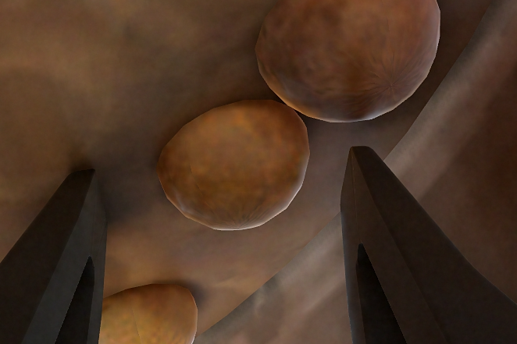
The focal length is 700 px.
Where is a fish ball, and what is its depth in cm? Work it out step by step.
Position in the image: (201, 177)
Edge pixels: (169, 200), (306, 131)
Apparent span = √((306 - 169)² + (200 - 131)²) = 153 px
True span ≈ 2.4 cm
Distance = focal length · true span / apparent span = 700 · 2.4 / 153 = 11.0 cm
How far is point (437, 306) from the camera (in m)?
0.07
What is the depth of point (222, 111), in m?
0.10
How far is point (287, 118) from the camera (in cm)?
10.8
